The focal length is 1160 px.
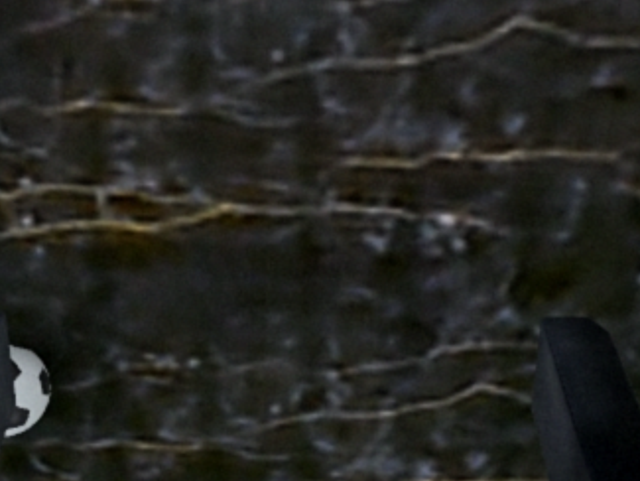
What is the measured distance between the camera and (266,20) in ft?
1.300

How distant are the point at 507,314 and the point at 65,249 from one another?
6.67 inches

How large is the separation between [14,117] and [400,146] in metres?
0.137

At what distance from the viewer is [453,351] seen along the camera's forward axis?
454 millimetres

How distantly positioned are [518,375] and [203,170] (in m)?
0.149

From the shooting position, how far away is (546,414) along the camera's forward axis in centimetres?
16.2

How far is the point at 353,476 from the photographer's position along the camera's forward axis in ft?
1.581

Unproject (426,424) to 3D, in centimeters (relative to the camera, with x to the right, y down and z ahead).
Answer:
(4.3, 7.5, 47.0)

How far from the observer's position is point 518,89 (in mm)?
406

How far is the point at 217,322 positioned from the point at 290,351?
0.031 m

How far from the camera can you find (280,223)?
1.412 ft

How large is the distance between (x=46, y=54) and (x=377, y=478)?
21.7cm

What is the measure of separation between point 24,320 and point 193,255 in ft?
0.240

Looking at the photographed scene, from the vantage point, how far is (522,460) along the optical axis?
0.477 metres

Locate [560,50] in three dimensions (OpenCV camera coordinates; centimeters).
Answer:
(8.2, -6.4, 40.0)

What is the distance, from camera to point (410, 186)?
0.423 meters

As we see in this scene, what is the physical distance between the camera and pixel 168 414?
0.469 m

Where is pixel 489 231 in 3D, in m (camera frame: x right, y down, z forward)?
(0.062, -0.003, 0.431)
